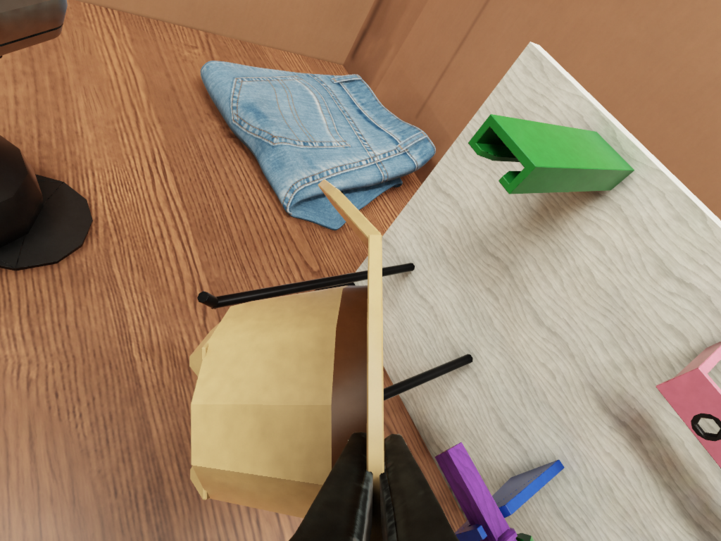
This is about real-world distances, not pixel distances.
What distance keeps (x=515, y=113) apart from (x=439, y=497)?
315mm

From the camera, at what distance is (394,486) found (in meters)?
0.07

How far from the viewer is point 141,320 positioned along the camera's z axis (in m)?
0.34

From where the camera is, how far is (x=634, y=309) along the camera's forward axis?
0.25 metres

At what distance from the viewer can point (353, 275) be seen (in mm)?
334

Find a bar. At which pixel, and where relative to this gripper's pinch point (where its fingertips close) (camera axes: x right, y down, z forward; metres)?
(486, 508), offset (0.070, 0.097, 0.157)

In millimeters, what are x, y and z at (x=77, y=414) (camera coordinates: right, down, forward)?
(-189, 96, 287)

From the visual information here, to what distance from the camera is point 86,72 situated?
48.3cm

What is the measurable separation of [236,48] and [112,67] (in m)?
0.21

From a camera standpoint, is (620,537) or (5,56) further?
(5,56)

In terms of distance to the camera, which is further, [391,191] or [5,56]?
[391,191]

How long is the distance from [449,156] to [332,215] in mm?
214

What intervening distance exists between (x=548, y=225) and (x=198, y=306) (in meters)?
0.29

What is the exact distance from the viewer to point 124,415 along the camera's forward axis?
300 mm

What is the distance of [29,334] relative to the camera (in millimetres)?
302

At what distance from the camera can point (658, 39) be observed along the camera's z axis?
43.0 cm

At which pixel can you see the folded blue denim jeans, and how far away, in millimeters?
(317,134), 549 millimeters

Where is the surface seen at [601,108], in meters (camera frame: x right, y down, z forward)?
(0.141, -0.094, 0.250)

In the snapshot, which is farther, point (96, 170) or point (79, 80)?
point (79, 80)
